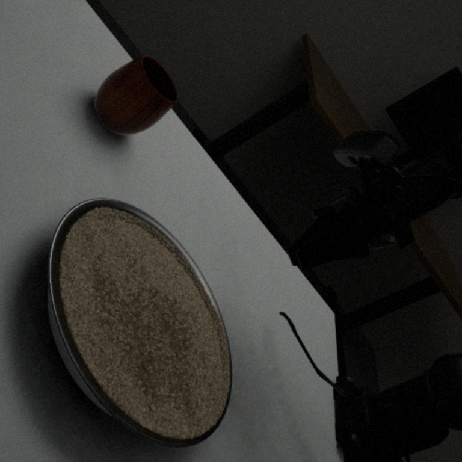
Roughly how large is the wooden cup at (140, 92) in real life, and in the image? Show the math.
Real size ≈ 9.8 cm
Edge pixels: (102, 121), (167, 72)
Size in the image = √((167 − 102)² + (121 − 72)²) = 81 px
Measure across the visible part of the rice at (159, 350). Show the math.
Real size ≈ 21.2 cm
Edge pixels: (83, 215), (205, 432)
Size in the image = √((205 − 83)² + (432 − 215)²) = 249 px
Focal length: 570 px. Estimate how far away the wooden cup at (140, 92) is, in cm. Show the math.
Depth = focal length × real size / size in the image = 570 × 9.8 / 81 = 69.0 cm
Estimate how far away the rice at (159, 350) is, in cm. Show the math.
Depth = focal length × real size / size in the image = 570 × 21.2 / 249 = 48.5 cm
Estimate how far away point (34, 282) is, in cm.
45.7
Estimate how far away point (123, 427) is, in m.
0.463
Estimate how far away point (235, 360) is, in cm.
66.2
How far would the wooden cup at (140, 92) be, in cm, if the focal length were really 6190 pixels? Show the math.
Depth = focal length × real size / size in the image = 6190 × 9.8 / 81 = 748.9 cm
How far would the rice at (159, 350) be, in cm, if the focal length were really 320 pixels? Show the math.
Depth = focal length × real size / size in the image = 320 × 21.2 / 249 = 27.2 cm
